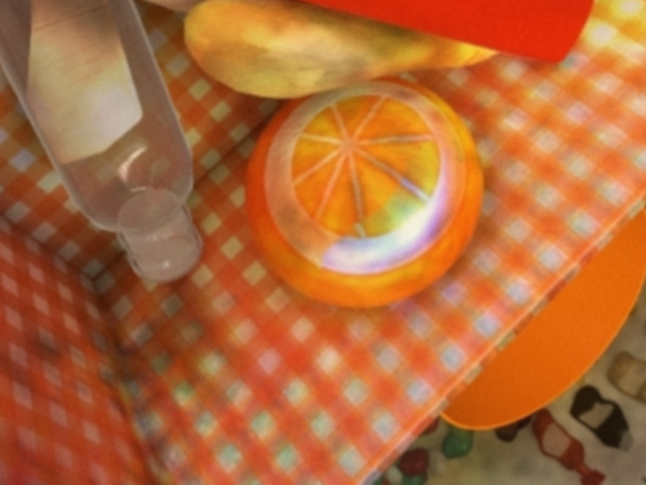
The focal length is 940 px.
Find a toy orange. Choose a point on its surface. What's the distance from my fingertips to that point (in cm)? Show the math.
Where the fingertips would meet: at (409, 420), depth ≈ 10.2 cm
Toy orange: at (323, 201), depth ≈ 20.1 cm
Ahead = object depth − fingertip depth = 20.1 − 10.2 = 9.9 cm
Right of the fingertips ≈ -1.4 cm
Down from the fingertips ≈ -1.8 cm
Straight-line distance = √(ahead² + right² + down²) = √(9.9² + (-1.4)² + (-1.8)²) = 10.2 cm
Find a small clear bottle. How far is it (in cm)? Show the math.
Position in the image: (97, 137)
Edge pixels: (23, 107), (149, 43)
Apparent size = √((149 − 23)² + (107 − 43)²) = 141 px
Physical size ≈ 3.0 cm
Distance from the camera = focal length × physical size ÷ apparent size = 940 × 3.0 ÷ 141 = 20.0 cm
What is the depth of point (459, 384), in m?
0.208
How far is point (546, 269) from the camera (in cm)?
21.3
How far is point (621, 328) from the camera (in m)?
0.286
